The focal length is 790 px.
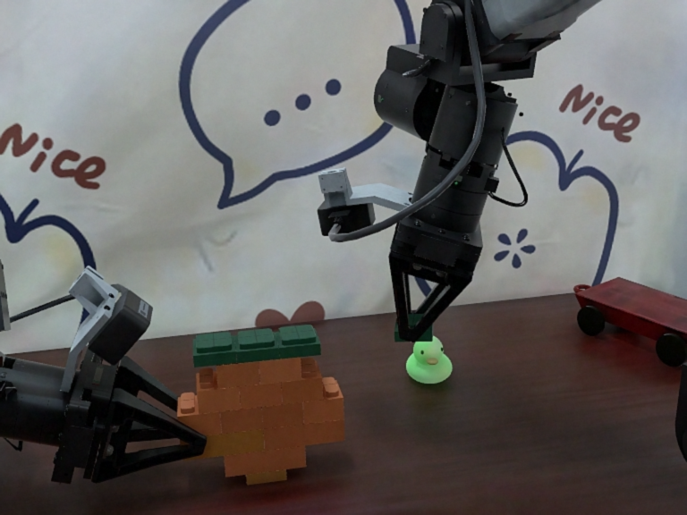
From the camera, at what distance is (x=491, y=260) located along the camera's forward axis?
950mm

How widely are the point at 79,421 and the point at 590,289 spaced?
579mm

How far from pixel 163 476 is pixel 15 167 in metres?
0.342

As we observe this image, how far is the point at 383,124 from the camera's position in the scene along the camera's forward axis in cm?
88.8

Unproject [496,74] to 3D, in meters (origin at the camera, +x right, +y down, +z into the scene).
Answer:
(0.112, -0.135, 0.578)

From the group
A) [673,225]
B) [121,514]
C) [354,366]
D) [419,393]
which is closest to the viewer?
[121,514]

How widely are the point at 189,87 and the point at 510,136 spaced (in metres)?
0.365

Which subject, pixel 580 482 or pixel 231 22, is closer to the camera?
pixel 580 482

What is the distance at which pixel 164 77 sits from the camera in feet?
2.512

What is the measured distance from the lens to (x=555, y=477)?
1.997ft

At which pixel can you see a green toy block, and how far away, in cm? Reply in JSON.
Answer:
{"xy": [204, 352], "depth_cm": 57.6}

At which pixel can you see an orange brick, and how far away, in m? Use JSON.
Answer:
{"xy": [287, 366], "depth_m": 0.589}

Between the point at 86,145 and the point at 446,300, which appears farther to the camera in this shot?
the point at 86,145

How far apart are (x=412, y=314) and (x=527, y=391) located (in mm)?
156

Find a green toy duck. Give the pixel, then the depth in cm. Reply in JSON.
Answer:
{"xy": [425, 354], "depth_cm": 74.4}

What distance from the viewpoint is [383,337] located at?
871 millimetres

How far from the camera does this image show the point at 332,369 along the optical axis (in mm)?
799

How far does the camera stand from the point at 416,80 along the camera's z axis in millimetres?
631

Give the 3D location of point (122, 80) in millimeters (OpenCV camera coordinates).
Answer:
(-212, -170, 752)

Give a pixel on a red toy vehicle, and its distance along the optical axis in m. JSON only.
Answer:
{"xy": [612, 304], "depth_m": 0.836}

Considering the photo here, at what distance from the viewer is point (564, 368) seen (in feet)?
2.574
